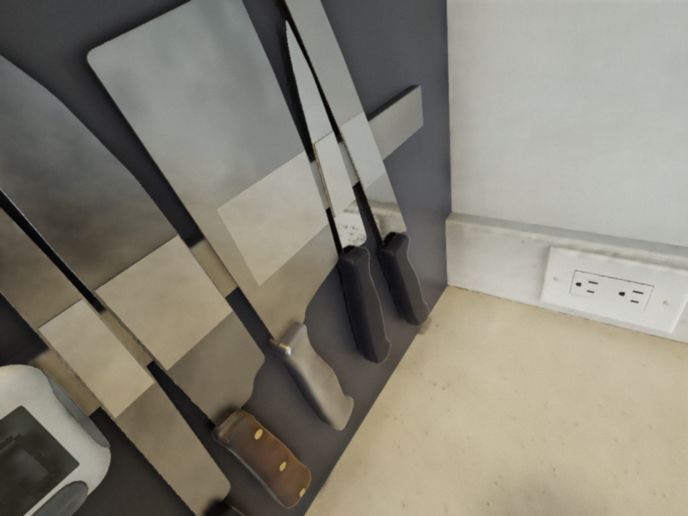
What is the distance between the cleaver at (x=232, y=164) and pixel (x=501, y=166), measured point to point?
approx. 32.2 centimetres
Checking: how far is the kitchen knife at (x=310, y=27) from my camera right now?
approx. 20.6 centimetres
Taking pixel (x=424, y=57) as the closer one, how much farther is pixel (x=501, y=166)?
approx. 7.3 centimetres
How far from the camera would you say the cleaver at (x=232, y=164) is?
approx. 18.2 centimetres
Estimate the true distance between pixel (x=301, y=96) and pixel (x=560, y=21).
approx. 24.7 centimetres
